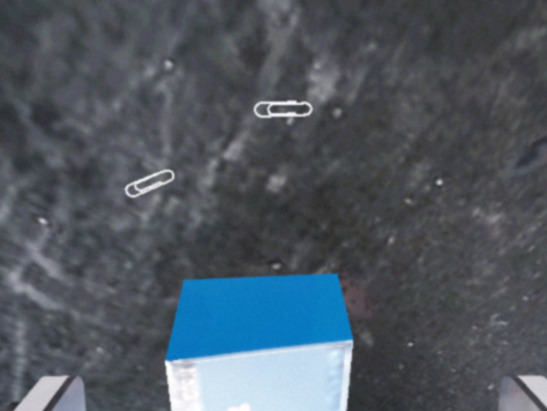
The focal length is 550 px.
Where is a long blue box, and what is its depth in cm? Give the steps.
Position in the image: (277, 408)
Opposite edges: (168, 381), (348, 381)
Span in pixels = 348 - 168 = 180 px
True span ≈ 4.9 cm
Distance = focal length * true span / span in pixels = 550 * 4.9 / 180 = 15.0 cm
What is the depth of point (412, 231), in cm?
29.5
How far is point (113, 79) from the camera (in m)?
0.26
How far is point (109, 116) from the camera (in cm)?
26.5
